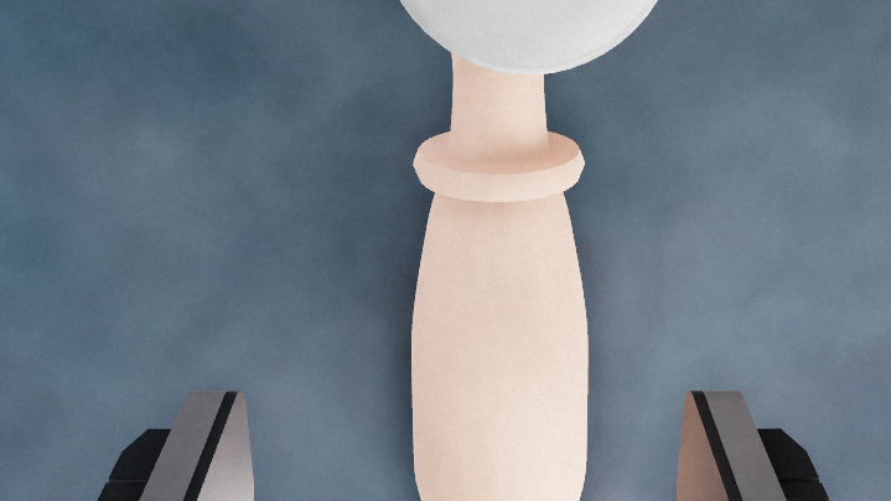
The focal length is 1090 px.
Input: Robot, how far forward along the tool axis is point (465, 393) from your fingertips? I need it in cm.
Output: 1.1 cm
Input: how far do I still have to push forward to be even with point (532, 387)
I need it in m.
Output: 0.011 m
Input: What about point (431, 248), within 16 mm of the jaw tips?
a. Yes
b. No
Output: b.
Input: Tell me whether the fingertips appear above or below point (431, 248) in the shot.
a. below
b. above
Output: a.
